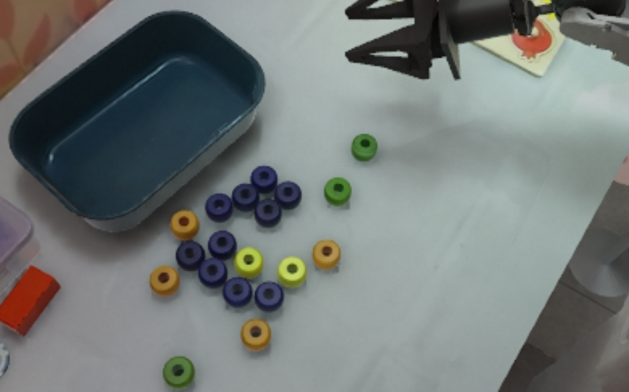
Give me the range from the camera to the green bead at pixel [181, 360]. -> 0.629 m
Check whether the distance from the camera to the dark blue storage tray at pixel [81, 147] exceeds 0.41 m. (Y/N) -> Y
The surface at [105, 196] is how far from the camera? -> 0.715 m
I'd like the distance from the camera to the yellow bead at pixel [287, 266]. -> 0.679 m
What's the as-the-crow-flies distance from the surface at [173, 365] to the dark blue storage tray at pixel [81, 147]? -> 0.260 m
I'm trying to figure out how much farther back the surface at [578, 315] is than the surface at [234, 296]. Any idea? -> 0.814 m
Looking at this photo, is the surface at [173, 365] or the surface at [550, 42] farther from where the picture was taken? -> The surface at [550, 42]
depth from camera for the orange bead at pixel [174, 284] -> 0.662 m
